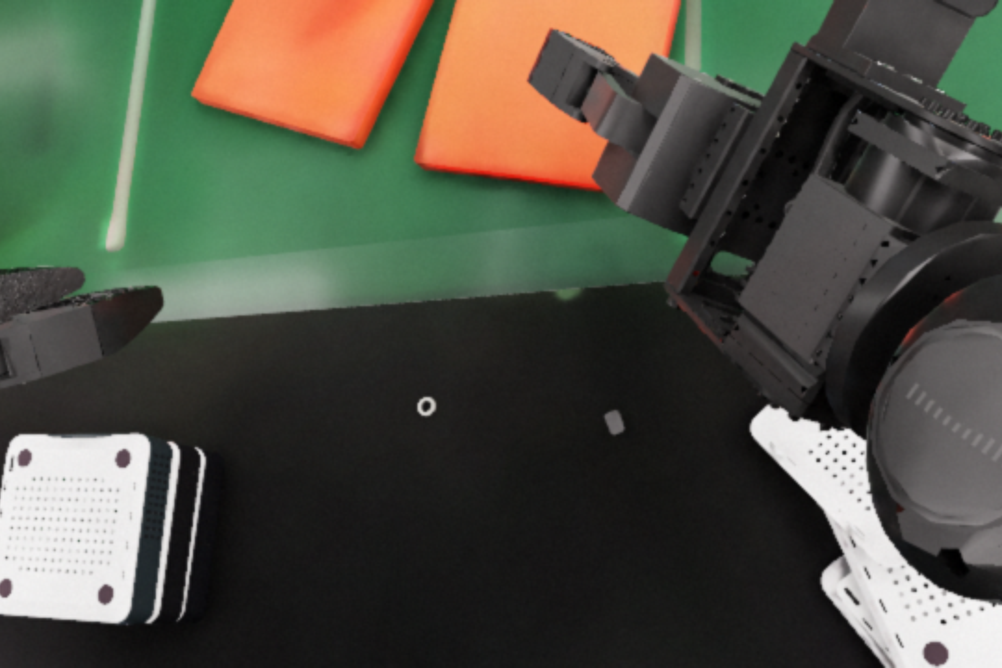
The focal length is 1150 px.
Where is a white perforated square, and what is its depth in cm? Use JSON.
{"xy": [23, 590], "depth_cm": 63.5}
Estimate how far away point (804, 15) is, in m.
0.618
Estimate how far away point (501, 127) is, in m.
0.662
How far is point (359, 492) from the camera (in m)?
0.655
